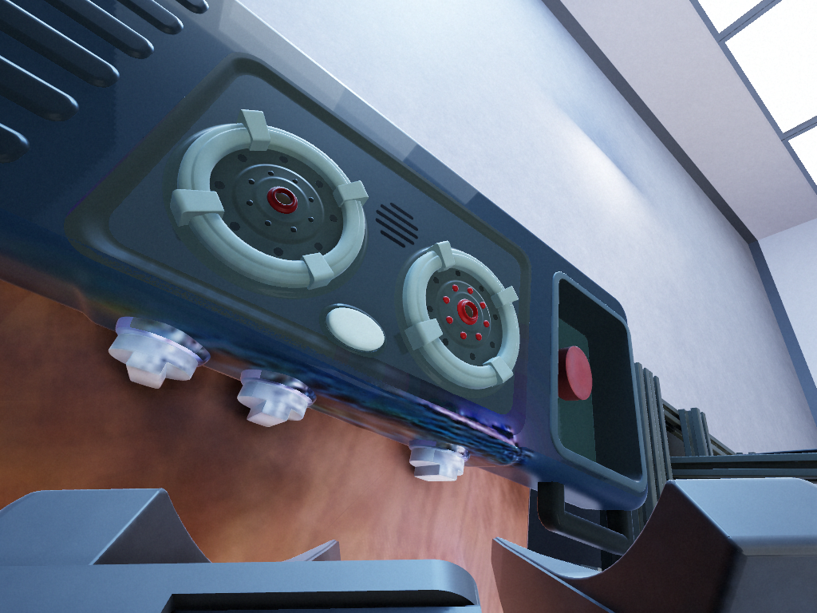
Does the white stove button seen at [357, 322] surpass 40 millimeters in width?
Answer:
Nope.
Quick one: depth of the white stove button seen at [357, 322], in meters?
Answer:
About 0.165 meters.
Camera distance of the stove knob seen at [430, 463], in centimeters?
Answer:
About 18.5 centimeters.
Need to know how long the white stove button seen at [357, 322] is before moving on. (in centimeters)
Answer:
About 2.8 centimeters.
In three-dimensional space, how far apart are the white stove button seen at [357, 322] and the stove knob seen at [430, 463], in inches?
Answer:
About 3.2 inches.
